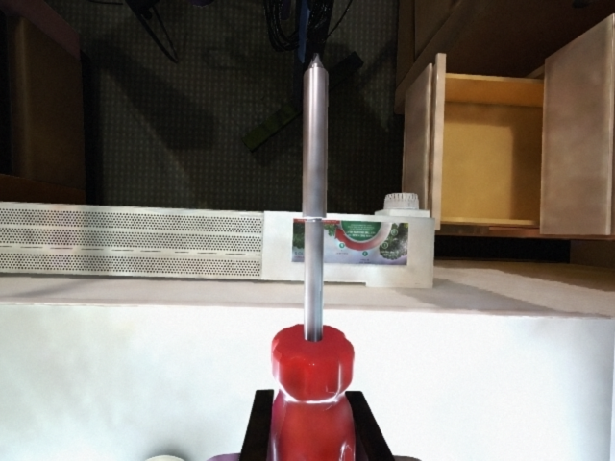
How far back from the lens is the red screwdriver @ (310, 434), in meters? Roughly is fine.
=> About 0.07 meters.
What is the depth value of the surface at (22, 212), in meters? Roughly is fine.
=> About 0.36 meters.
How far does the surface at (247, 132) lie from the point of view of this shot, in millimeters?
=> About 989 millimeters.
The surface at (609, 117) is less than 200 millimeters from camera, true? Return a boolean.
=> False
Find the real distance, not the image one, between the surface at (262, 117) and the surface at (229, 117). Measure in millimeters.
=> About 145 millimeters.
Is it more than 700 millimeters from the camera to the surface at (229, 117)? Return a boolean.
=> True
